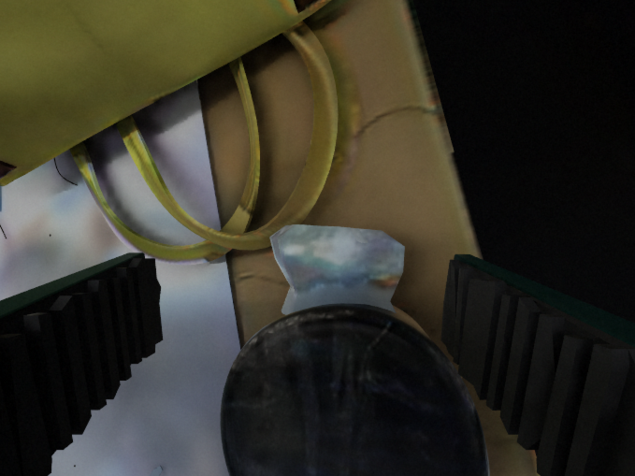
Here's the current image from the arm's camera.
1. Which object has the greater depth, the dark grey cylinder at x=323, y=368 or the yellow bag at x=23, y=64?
The yellow bag.
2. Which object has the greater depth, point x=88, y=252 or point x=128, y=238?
Point x=88, y=252.
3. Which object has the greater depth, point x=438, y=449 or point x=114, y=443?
Point x=114, y=443.
